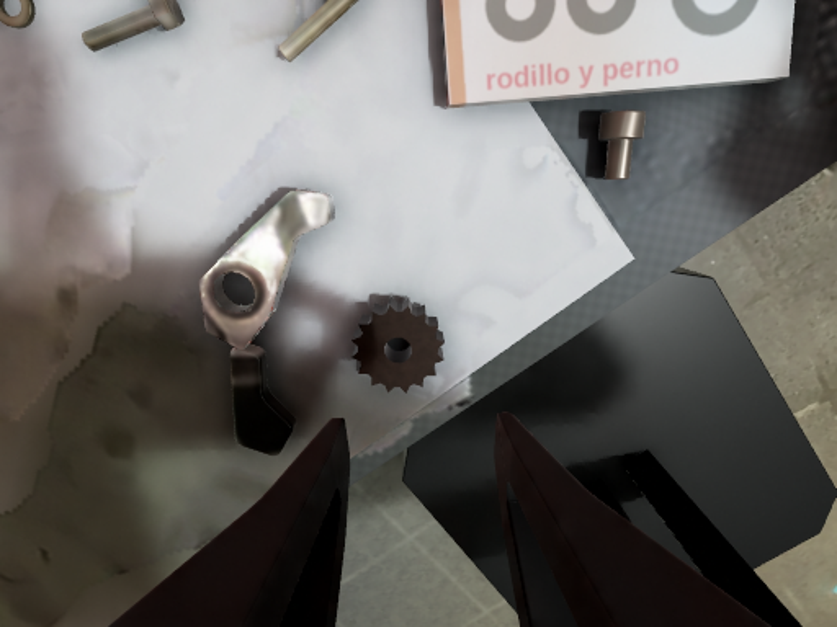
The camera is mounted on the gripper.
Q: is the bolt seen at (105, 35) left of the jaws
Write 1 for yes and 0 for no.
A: 1
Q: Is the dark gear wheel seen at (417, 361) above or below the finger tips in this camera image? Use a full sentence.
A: The dark gear wheel seen at (417, 361) appears above the finger tips in the camera image.
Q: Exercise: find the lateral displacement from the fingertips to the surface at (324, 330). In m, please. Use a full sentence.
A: The off-center distance of the surface at (324, 330) from the gripper centerline is 0.03 m left.
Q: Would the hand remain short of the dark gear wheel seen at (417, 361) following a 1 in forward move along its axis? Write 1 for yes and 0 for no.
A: 1
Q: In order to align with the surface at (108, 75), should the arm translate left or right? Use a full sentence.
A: With respect to the fingers, the surface at (108, 75) is located on the left.
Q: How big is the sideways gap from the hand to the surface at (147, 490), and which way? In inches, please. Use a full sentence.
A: Taken left-right from the claw, the surface at (147, 490) is located 4 in left.
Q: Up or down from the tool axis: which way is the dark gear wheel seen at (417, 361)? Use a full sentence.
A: In the gripper's frame, the vertical direction toward the dark gear wheel seen at (417, 361) is down.
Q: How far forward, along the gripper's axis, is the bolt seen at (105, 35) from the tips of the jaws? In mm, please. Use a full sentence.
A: Counting only the direction the gripper points, the bolt seen at (105, 35) is ahead of the jaw tips by 85 mm.
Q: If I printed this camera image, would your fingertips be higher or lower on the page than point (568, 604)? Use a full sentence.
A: In the camera image, the fingertips appear higher than point (568, 604).
